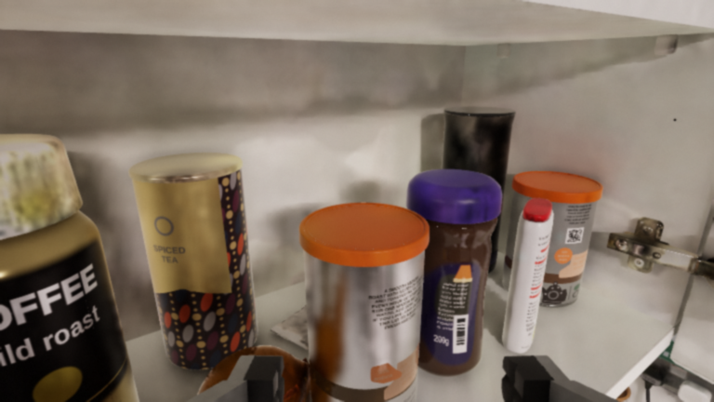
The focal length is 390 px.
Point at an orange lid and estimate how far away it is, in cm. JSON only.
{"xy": [387, 228], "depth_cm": 22.7}
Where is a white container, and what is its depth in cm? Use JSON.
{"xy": [528, 265], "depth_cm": 29.1}
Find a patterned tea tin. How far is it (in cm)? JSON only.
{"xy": [202, 321], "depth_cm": 28.7}
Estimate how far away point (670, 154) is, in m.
0.33
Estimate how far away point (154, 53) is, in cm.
29.0
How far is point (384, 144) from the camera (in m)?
0.44
